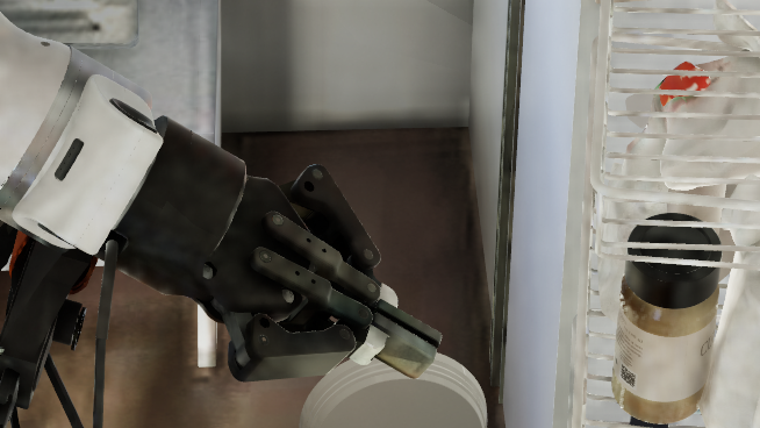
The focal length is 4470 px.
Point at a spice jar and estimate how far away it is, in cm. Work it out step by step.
Pixel: (643, 376)
Endpoints: (614, 346), (712, 356)
Apparent span = √((712 - 614)² + (356 - 346)²) = 99 px
True span ≈ 4.6 cm
Distance = focal length × true span / apparent span = 4470 × 4.6 / 99 = 207.7 cm
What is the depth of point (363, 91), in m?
3.929
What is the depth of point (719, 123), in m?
2.105
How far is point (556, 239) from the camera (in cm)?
327.3
